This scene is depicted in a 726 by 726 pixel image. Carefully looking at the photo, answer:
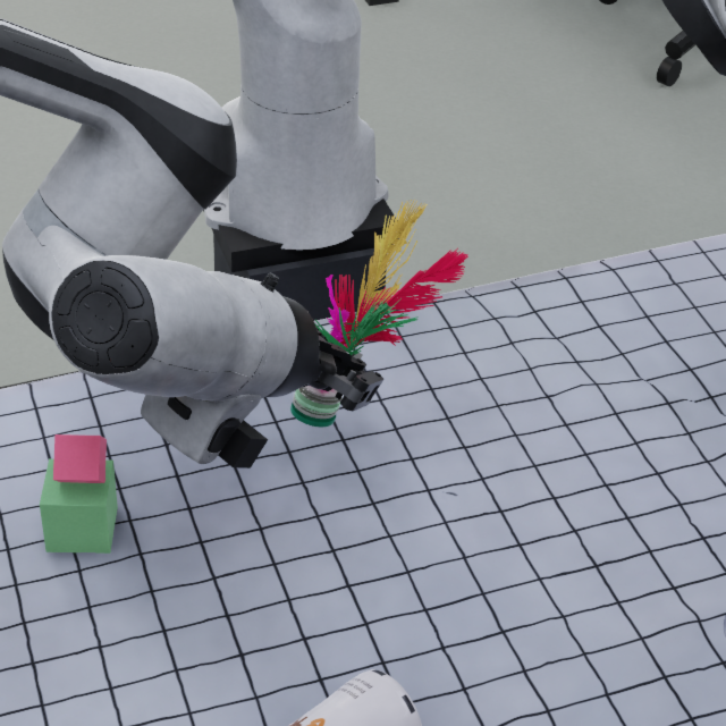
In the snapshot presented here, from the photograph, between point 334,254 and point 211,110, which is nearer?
point 211,110

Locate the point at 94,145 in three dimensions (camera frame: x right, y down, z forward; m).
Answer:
(-0.170, -0.138, 0.950)

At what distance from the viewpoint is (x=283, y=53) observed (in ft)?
4.333

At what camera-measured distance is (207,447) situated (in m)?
1.040

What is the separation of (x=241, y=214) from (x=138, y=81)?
499 millimetres

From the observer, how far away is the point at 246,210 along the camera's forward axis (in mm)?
1433

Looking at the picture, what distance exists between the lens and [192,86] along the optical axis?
97.2cm

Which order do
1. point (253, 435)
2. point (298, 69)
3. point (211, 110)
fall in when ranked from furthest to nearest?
1. point (298, 69)
2. point (253, 435)
3. point (211, 110)

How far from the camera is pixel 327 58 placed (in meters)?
1.328

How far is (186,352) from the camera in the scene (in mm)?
922

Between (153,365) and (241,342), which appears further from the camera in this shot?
(241,342)

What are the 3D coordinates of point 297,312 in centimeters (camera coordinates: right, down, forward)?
(-4.7, -3.6, 107.2)

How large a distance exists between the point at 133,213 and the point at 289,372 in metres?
0.175

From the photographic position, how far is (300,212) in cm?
141.8

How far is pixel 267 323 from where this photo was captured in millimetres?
1003

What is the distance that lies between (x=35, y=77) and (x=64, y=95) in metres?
0.022

